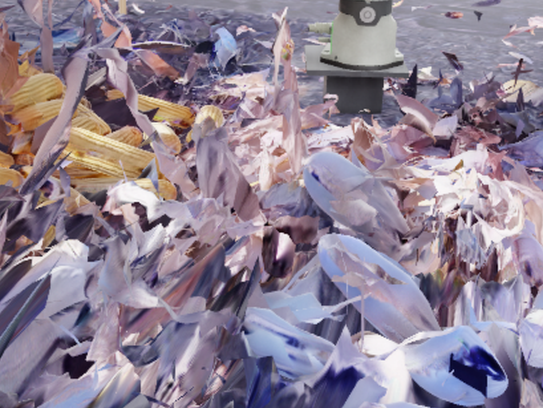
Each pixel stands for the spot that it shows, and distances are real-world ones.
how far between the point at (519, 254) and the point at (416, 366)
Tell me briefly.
308 millimeters or so.
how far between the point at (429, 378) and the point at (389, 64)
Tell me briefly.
1108 millimeters or so.
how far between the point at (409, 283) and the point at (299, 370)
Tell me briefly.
178 millimeters or so.
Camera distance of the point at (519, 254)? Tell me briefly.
The camera is 1181 millimeters from the point at (519, 254).
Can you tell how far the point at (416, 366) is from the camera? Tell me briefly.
956 millimeters from the camera.
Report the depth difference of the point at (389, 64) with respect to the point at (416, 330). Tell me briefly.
901 millimeters behind.
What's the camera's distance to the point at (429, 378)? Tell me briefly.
About 944 millimeters.
